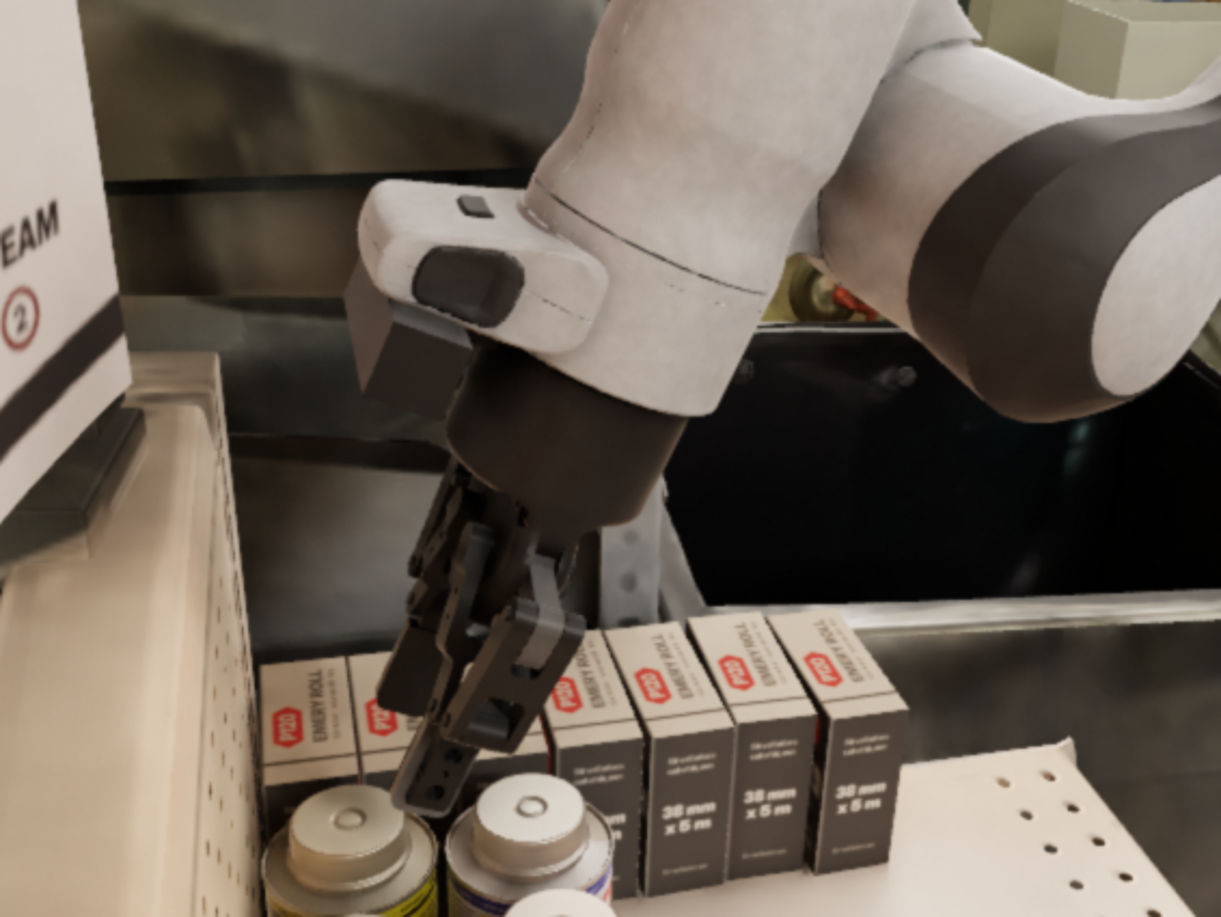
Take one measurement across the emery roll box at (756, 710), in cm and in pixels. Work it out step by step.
True span ~ 12.2 cm
Edges: (740, 612), (783, 871)
Span in the image = sqrt((783 - 740)**2 + (871 - 612)**2) = 263 px
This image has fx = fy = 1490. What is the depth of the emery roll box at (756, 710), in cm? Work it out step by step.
Distance = focal length * true span / span in the image = 1490 * 12.2 / 263 = 69.1 cm
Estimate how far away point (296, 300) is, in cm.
89.8
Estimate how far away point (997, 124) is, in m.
0.456
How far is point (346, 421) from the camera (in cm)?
93.5
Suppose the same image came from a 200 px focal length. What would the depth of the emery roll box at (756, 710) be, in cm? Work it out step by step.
Distance = focal length * true span / span in the image = 200 * 12.2 / 263 = 9.3 cm
